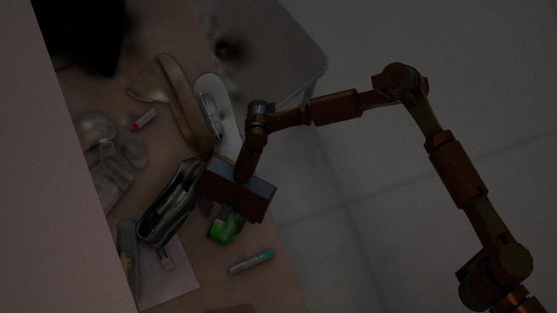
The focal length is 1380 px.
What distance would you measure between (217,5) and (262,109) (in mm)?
760

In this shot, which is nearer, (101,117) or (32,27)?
(32,27)

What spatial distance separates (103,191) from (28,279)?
3.508 feet

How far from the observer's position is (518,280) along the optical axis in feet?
8.295

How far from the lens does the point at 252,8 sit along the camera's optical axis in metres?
3.520

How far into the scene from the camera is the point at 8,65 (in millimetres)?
2039

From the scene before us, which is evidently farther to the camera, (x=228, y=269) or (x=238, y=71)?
(x=238, y=71)

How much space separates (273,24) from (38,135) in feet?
5.138

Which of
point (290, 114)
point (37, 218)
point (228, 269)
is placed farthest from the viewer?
point (228, 269)

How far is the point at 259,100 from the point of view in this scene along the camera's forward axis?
2.841 m

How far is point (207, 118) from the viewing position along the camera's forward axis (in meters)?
3.101

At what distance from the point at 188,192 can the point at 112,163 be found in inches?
7.81

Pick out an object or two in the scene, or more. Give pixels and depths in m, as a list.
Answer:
- white rounded mat [213, 87]: 3.122 m
- pencil case [181, 198]: 2.956 m
- white paper [155, 282]: 2.988 m
- white tube [134, 126]: 3.071 m

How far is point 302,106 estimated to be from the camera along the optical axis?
9.114ft

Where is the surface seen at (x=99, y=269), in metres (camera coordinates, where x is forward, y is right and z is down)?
(1.961, -0.254, 0.160)

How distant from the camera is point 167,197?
2.968 metres

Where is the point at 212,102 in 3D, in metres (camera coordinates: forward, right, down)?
(3.112, -0.148, -0.122)

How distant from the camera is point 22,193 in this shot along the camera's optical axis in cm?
198.6
